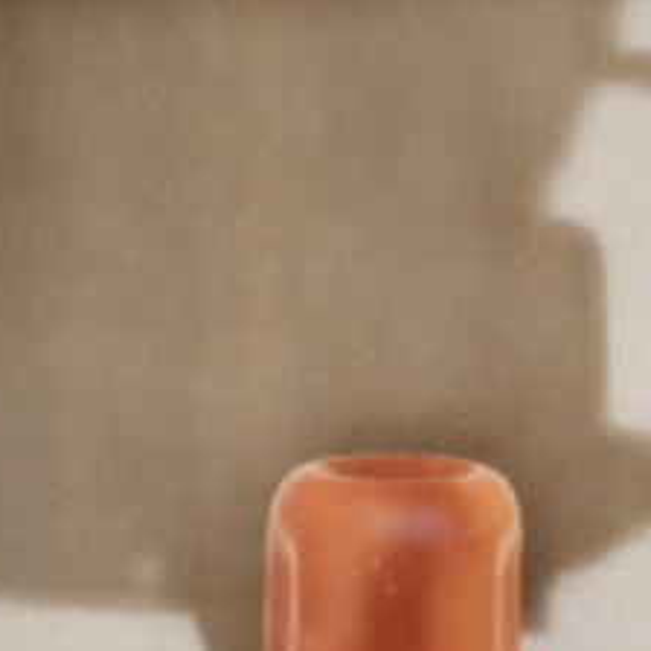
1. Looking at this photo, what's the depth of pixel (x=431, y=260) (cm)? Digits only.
12.4
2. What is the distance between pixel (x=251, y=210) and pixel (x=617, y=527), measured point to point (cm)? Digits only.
8.6
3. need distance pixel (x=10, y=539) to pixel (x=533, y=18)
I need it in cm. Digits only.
13.5
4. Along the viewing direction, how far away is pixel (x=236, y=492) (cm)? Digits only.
12.9
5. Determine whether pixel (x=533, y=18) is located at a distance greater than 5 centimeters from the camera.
yes
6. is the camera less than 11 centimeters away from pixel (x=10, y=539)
no
